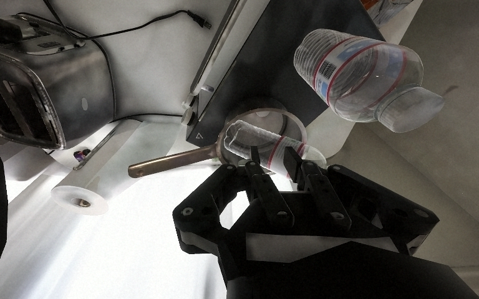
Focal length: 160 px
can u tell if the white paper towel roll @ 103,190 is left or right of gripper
Looks like left.
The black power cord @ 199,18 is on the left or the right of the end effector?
I'm going with left.
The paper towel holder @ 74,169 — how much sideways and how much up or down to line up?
Shift it 40.3 centimeters left and 10.9 centimeters down.
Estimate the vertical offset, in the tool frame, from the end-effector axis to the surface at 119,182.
The up/down offset of the surface at 119,182 from the tool axis, in gripper coordinates, is 15.9 centimeters down.
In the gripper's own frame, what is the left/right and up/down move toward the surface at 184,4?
The gripper should go 15.8 centimeters left and 22.9 centimeters up.
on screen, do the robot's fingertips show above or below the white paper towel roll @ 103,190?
In the camera image, the robot's fingertips are above the white paper towel roll @ 103,190.
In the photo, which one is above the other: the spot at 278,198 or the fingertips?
The fingertips appear above the spot at 278,198 in the photo.
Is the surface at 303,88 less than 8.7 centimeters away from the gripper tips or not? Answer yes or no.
No
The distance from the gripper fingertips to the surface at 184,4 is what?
Close to 40.8 centimeters.
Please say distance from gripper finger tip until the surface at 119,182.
I estimate 40.4 centimeters.
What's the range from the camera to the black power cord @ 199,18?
34.9 centimeters or so.
